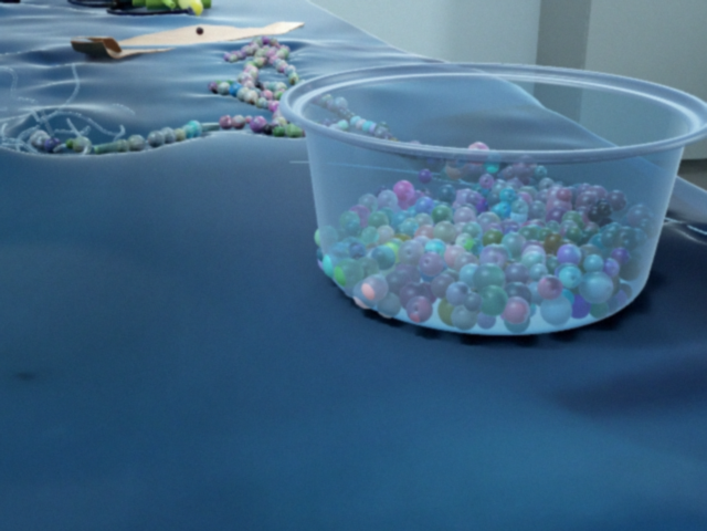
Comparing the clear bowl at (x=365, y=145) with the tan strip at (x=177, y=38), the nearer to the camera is the clear bowl.
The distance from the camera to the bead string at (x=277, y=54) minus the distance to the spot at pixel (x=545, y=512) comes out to 0.570m.
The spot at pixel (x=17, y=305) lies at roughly 0.305m from the camera.
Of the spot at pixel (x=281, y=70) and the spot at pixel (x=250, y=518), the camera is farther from the spot at pixel (x=281, y=70).
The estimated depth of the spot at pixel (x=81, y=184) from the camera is 0.414m.
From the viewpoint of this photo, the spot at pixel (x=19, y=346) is 0.277m away.
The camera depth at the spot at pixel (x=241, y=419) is 0.237m.
